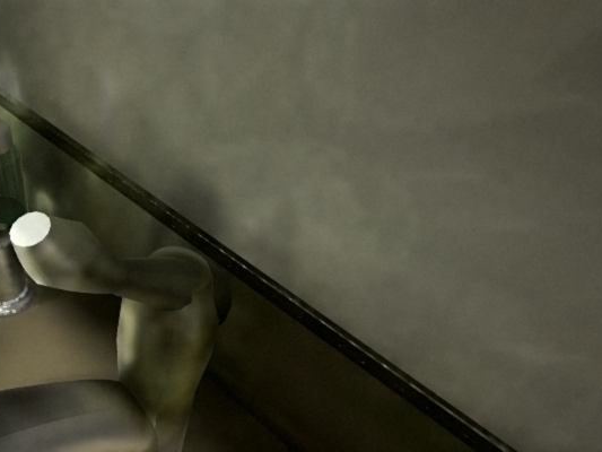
the surface at column 260, row 60 depth value (inches) = 8.5
estimated 3D distance, the surface at column 179, row 303 to the faucet near column 85, row 266 (inches) = 2.3
more distant of the surface at column 40, row 7 / the faucet near column 85, row 266 = surface at column 40, row 7
camera-to-surface at column 569, row 127 distance (inches) = 6.0
